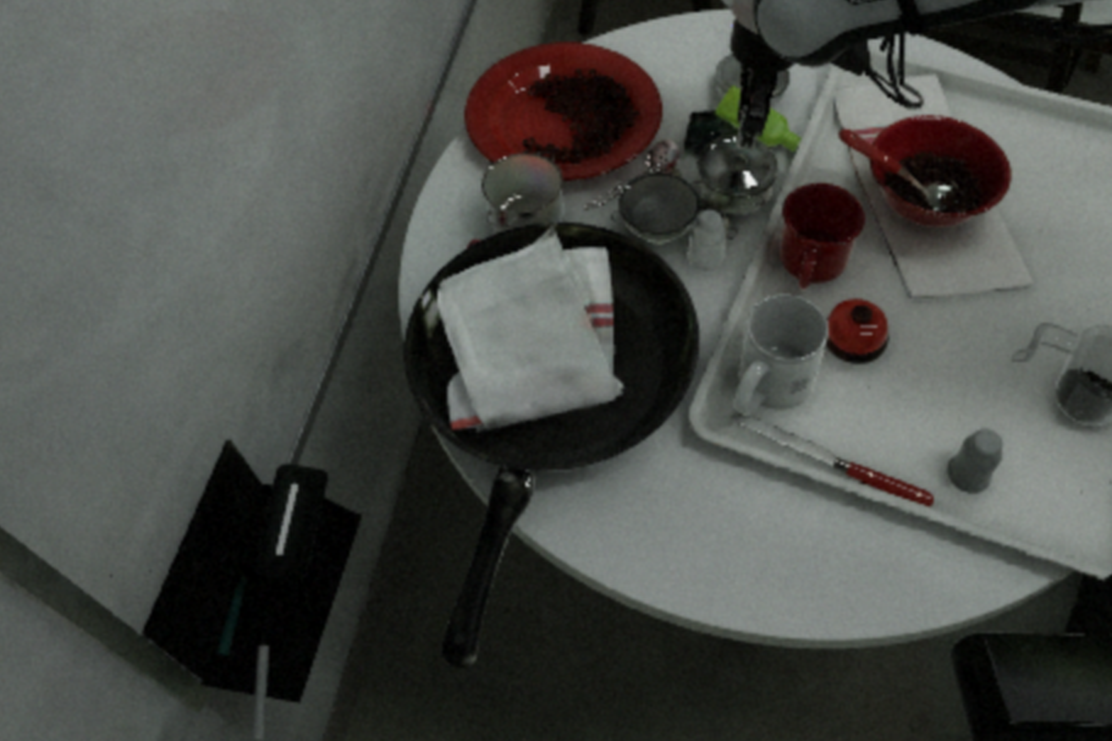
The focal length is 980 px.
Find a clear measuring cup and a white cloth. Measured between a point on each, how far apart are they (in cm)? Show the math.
Clear measuring cup: at (1088, 350), depth: about 102.4 cm
White cloth: at (538, 363), depth: about 101.4 cm
Gap across the image: about 57.1 cm
Depth gap = 102.4 - 101.4 = 1.0 cm
Total distance = sqrt(gap across the image^2 + depth gap^2) = sqrt(57.1^2 + 1.0^2) = 57.1 cm
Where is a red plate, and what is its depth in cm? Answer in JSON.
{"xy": [502, 106], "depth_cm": 132.0}
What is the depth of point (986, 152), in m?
1.19
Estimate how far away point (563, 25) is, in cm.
255.7
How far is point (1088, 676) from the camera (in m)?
0.37
